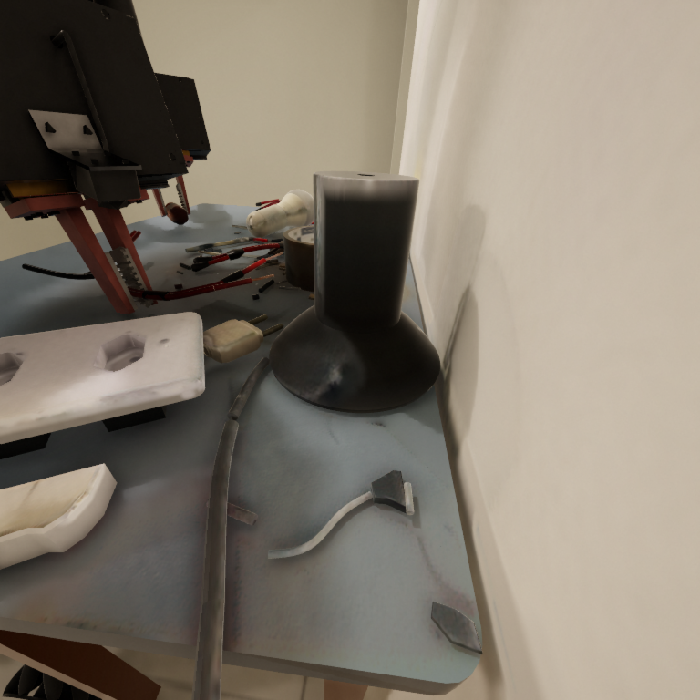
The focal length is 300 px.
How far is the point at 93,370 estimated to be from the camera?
13.4cm

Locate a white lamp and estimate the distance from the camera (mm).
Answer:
(267, 220), 436 mm

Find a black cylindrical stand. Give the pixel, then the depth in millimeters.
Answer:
(369, 366), 163 millimeters

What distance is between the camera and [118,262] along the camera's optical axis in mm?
216

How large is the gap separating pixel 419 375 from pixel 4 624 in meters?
0.182

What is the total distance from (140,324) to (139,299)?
80 mm

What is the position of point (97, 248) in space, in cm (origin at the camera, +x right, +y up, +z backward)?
(-16.4, 6.6, -19.6)

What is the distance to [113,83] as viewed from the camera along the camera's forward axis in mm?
185

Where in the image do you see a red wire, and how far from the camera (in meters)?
[154,294], 0.208 meters

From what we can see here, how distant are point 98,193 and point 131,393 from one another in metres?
0.120

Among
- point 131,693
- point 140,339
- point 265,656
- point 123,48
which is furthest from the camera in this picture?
point 131,693

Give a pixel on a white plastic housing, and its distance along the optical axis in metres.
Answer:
[48, 501], 0.101 metres

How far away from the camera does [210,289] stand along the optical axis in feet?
0.696

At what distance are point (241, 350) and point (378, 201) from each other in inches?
4.80

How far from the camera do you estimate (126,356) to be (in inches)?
6.17

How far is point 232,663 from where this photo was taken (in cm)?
9.3

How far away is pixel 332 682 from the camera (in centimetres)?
24.9

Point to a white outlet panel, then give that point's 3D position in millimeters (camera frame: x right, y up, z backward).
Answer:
(103,375), at (-108, -11, -132)

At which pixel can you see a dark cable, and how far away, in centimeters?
[212, 604], 8.7 centimeters

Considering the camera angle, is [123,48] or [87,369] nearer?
[87,369]

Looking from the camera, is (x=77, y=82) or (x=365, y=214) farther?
(x=77, y=82)

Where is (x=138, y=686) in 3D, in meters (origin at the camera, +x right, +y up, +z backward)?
(-0.368, -0.586, -0.523)

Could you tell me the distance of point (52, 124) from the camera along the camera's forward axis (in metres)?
0.162
